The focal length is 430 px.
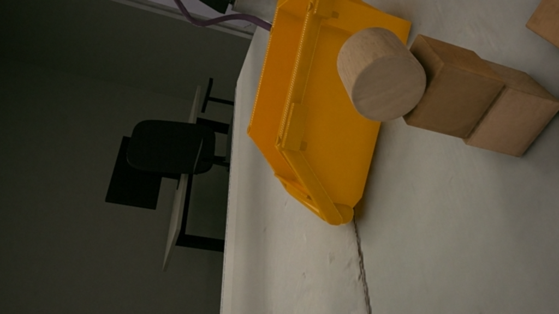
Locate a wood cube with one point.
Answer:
(459, 82)

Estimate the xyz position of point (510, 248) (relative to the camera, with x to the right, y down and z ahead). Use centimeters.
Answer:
(10.4, 4.1, 19.3)

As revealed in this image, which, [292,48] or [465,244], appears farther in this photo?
[292,48]

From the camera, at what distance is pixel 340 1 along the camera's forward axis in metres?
0.299

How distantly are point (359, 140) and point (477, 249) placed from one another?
13.4cm

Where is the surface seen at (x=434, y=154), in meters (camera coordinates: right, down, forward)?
(0.094, -0.001, 0.259)

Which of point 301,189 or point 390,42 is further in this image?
point 301,189

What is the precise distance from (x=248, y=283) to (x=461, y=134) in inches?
18.76

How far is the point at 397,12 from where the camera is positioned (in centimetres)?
34.1

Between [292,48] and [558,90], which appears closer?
[558,90]

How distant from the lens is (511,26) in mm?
219

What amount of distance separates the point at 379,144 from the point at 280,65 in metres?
0.131

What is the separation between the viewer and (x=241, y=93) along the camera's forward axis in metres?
1.016

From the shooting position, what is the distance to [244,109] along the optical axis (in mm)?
927

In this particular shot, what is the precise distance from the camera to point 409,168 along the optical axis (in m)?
0.282

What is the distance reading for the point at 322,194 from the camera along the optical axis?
311 millimetres

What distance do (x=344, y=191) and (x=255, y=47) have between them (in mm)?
688

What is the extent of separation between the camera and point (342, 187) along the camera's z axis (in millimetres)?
327

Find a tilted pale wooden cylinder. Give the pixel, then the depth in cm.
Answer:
(387, 66), 16.3 cm
